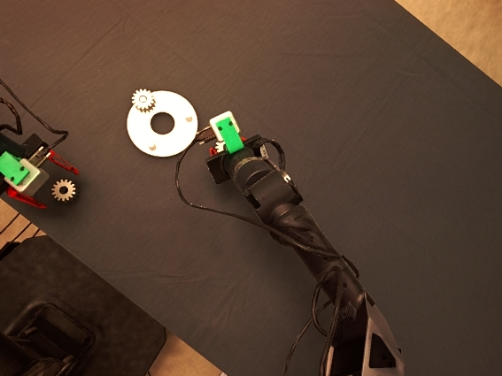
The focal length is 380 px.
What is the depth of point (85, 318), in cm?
122.9
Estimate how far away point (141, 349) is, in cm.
123.6
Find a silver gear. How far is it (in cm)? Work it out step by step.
Location: (59, 191)
Edge pixels: (61, 201), (70, 180)
Span in pixels = sqrt((70 - 61)^2 + (201 - 180)^2) = 23 px
True span: about 4.1 cm
Depth = focal length * true span / span in pixels = 380 * 4.1 / 23 = 67.7 cm
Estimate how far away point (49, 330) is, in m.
1.221
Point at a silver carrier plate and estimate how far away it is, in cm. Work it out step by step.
Location: (161, 149)
Edge pixels: (139, 147), (185, 100)
Span in pixels = sqrt((185 - 139)^2 + (147 - 100)^2) = 66 px
True span: about 13.5 cm
Depth = focal length * true span / span in pixels = 380 * 13.5 / 66 = 77.7 cm
